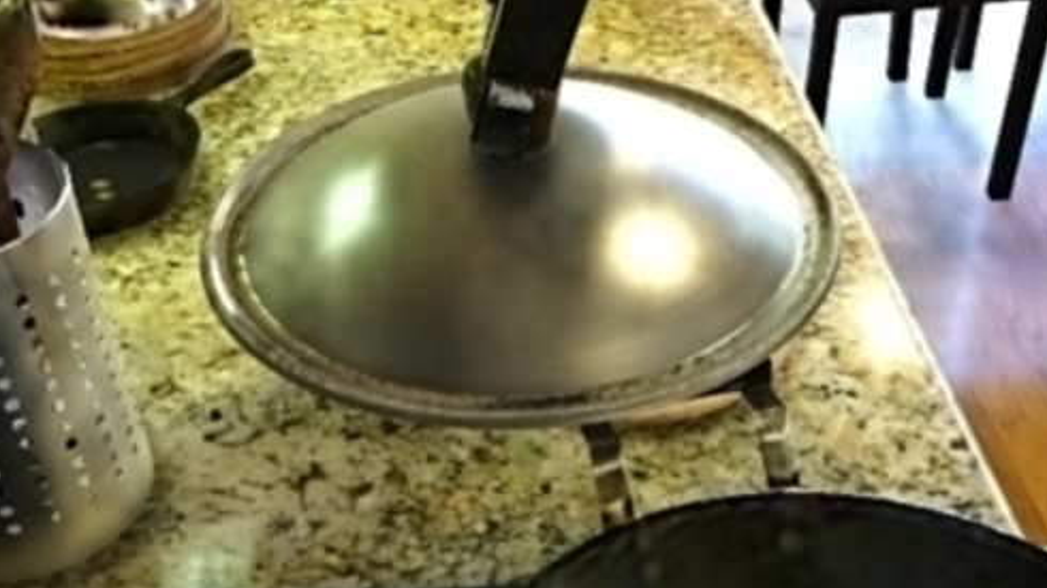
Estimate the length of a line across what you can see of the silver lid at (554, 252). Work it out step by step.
Actual size ≈ 26.4 cm
Edge pixels: (213, 205), (830, 290)
Size in the image = √((830 - 213)² + (290 - 205)²) = 623 px
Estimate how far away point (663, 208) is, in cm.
50.7
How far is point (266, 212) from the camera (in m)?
0.560
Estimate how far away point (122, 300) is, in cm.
82.3
